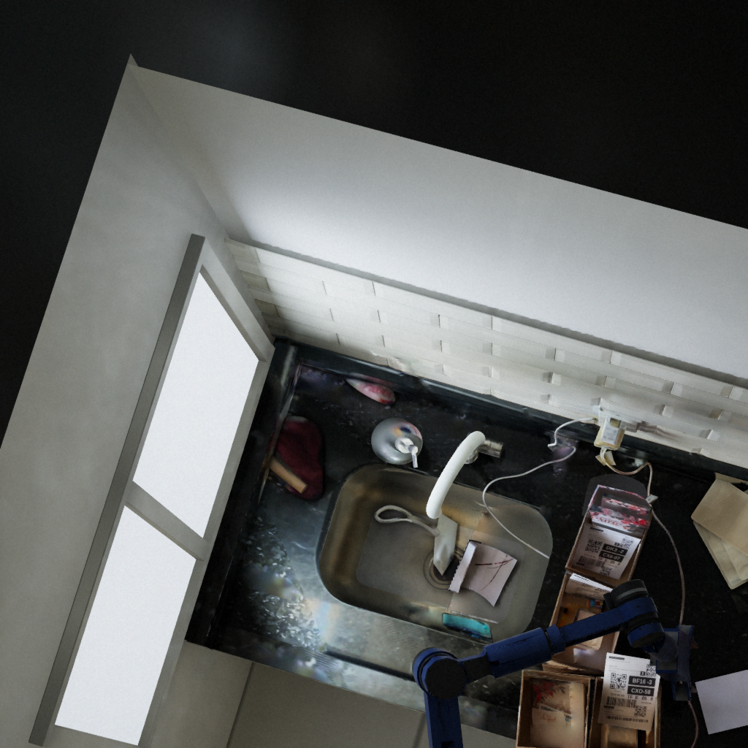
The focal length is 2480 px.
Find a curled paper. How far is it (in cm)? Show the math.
Location: (487, 566)
Edge pixels: (459, 563), (504, 582)
Size in the image = sqrt((504 - 459)^2 + (582 - 563)^2) = 49 px
Actual size: about 10.0 cm
Distance from the camera = focal length * actual size / size in the image = 2480 * 10.0 / 49 = 506.1 cm
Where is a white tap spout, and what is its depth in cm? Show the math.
Location: (448, 479)
Edge pixels: (428, 515), (478, 431)
Size in the image = sqrt((478 - 428)^2 + (515 - 431)^2) = 98 px
Actual size: about 17.9 cm
Distance from the camera = focal length * actual size / size in the image = 2480 * 17.9 / 98 = 453.0 cm
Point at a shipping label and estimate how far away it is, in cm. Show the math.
Location: (635, 709)
Edge pixels: (602, 687), (656, 696)
Size in the image = sqrt((656 - 602)^2 + (696 - 687)^2) = 55 px
Actual size: about 10.2 cm
Distance from the camera = focal length * actual size / size in the image = 2480 * 10.2 / 55 = 459.9 cm
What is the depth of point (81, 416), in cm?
358.5
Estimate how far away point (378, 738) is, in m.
5.672
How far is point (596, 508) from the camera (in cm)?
470.4
